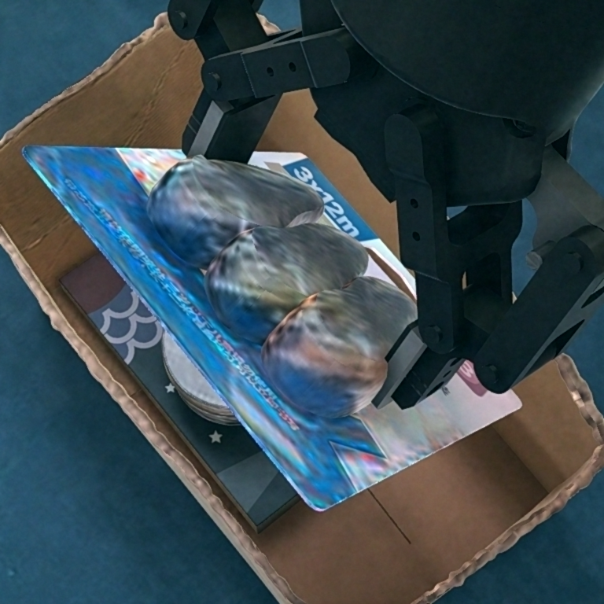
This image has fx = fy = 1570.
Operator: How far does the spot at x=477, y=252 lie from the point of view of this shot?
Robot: 39.5 centimetres
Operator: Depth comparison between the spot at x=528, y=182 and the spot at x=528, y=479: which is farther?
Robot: the spot at x=528, y=479
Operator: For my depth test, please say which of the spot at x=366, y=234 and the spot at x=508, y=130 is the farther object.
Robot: the spot at x=366, y=234
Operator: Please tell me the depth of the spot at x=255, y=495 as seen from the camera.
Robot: 68.6 centimetres
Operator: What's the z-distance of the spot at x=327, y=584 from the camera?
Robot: 69.2 centimetres
